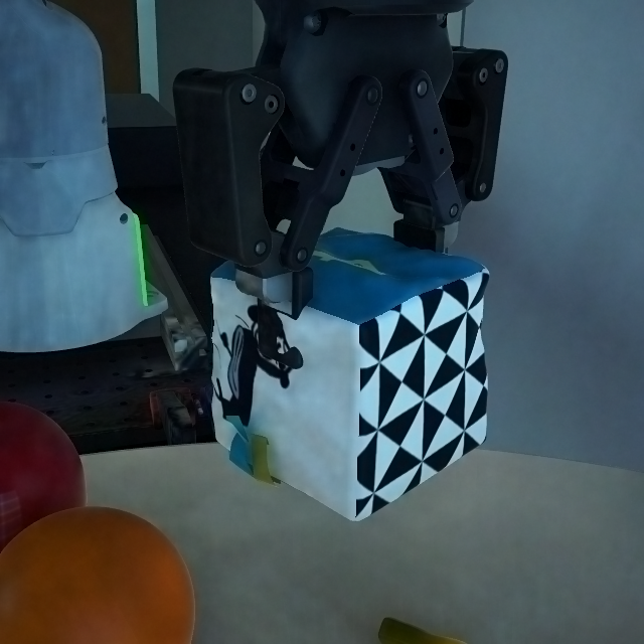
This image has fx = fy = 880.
Question: How far does the camera sit from the plush cube located at x=414, y=315 (centimeters)? Leave out the unit.
Answer: 30.5

Question: Where along the depth axis is the spot at x=20, y=258, counting from the camera (centimeters)? Leave out the unit.
Answer: 63.2

Question: How far is the spot at x=161, y=122 from me, looking through this camera (centimeters)? Leave out the unit.
Answer: 130.2

Question: Identify the one closer to the camera: the spot at x=467, y=290 or the spot at x=260, y=556.
Answer: spot at x=467, y=290

Question: i need the depth for the spot at x=230, y=118
Use centimeters. Leave out the unit.
Answer: 25.5

